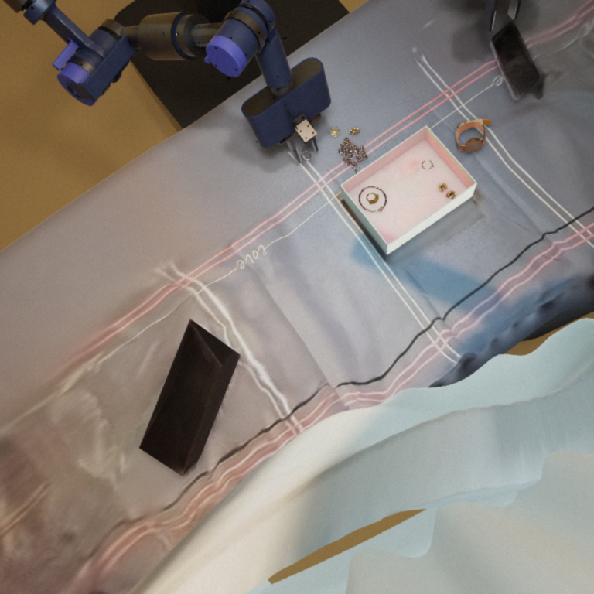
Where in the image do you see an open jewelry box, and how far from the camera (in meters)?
(418, 192), 1.048 meters

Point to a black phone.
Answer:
(524,73)

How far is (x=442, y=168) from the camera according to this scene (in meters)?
1.053

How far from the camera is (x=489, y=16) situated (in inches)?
37.74

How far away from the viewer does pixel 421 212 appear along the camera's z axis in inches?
40.85

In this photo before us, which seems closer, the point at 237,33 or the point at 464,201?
the point at 237,33

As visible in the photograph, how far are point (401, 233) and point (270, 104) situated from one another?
0.339 m

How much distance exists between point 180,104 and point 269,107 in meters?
0.695

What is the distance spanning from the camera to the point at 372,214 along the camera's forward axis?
105.1 cm

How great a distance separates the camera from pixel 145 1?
1608mm

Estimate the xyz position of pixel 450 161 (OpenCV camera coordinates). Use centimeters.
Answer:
(29.1, -25.7, 102.6)

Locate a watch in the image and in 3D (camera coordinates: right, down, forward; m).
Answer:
(476, 147), at (0.345, -0.289, 1.044)

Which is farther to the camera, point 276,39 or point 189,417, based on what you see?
point 189,417

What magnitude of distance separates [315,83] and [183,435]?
0.643m

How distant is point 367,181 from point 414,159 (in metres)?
0.100

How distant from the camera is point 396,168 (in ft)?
3.495

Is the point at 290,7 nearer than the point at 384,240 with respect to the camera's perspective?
No

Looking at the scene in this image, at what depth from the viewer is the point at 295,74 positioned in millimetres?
935

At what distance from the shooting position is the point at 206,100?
4.953 feet

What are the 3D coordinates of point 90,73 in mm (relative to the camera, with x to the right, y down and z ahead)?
(-364, -394, 952)

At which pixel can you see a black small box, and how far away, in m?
(182, 439), 0.921 m
